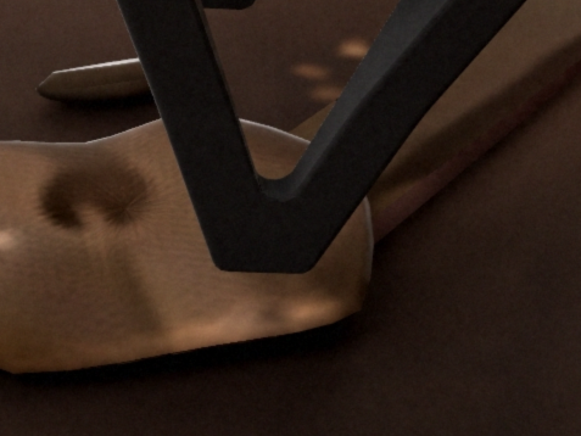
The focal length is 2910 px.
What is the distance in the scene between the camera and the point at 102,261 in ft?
1.490

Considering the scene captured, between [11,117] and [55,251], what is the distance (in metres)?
0.065

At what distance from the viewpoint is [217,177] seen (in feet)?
1.346

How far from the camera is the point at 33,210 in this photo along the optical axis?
0.465m

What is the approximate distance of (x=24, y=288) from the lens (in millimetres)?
451

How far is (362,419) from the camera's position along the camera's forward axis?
439mm

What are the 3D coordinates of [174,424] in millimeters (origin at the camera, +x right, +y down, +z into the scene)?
(-17, 31, 439)

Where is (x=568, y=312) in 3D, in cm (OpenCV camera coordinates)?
(4.4, 1.5, 46.3)

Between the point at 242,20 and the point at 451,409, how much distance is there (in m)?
0.128

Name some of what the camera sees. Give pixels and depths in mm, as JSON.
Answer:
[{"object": "small wood chip", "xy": [83, 83], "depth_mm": 512}]

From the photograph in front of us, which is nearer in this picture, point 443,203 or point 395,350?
point 395,350

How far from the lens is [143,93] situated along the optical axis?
51.6cm

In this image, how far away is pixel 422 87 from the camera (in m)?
0.401

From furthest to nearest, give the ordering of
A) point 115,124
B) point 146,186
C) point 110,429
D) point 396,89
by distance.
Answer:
point 115,124 → point 146,186 → point 110,429 → point 396,89

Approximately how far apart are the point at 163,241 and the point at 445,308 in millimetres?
46

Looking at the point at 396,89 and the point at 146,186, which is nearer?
the point at 396,89

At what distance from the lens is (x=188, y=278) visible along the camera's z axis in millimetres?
450

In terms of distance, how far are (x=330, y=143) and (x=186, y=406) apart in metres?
0.056
